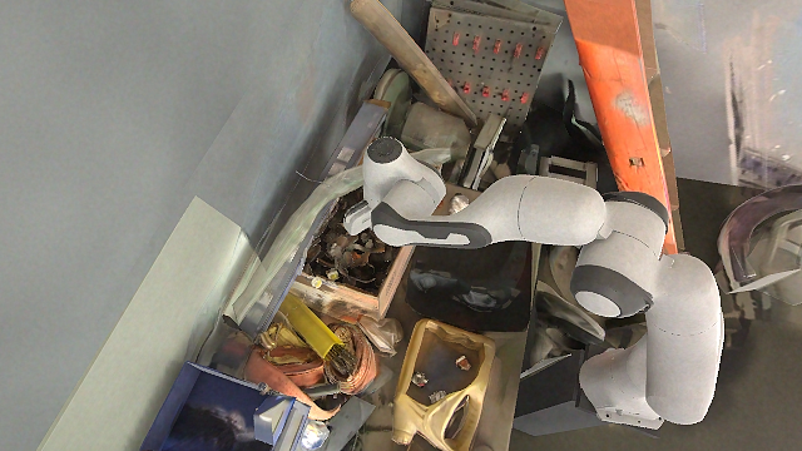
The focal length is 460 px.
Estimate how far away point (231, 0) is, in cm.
69.2
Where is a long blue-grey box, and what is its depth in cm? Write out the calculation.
Position in the image: (287, 273)
Edges: (247, 334), (325, 205)
Size in pixels = √((325 − 247)² + (334 − 205)²) = 151 px
Physical size ≈ 33.0 cm
Depth = focal length × physical size ÷ size in pixels = 460 × 33.0 ÷ 151 = 100.5 cm
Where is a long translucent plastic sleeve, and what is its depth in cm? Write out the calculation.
Position in the image: (354, 176)
Edges: (233, 306), (357, 165)
Size in pixels = √((357 − 233)² + (306 − 165)²) = 188 px
Physical size ≈ 41.8 cm
Depth = focal length × physical size ÷ size in pixels = 460 × 41.8 ÷ 188 = 102.3 cm
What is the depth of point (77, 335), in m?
0.590
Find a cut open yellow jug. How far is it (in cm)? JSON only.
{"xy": [441, 340], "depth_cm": 122.6}
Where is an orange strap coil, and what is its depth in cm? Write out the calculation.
Position in the image: (365, 376)
Edges: (350, 323), (350, 394)
Size in pixels = 394 − 323 = 71 px
Physical size ≈ 17.3 cm
Depth = focal length × physical size ÷ size in pixels = 460 × 17.3 ÷ 71 = 112.1 cm
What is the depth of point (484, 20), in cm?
161.9
